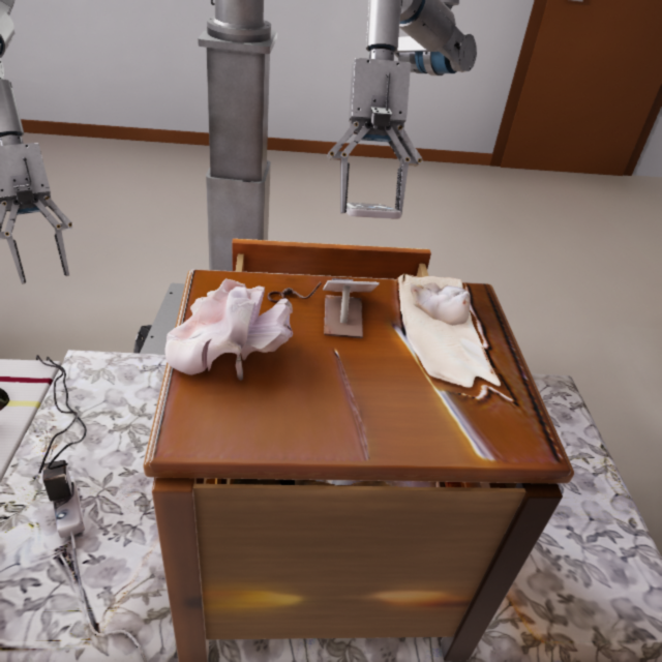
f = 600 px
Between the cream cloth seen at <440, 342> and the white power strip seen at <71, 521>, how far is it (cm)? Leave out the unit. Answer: 76.2
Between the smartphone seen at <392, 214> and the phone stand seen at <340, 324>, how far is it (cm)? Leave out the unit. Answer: 17.4
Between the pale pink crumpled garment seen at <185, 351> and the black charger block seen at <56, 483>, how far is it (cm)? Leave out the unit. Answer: 54.8
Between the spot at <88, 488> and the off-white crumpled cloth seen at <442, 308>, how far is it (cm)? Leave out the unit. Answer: 80.1
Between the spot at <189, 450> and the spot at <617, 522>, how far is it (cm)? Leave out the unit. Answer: 99.4
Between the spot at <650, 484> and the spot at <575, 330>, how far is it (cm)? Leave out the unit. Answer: 81.1
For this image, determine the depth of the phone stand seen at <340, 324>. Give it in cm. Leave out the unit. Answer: 87.9
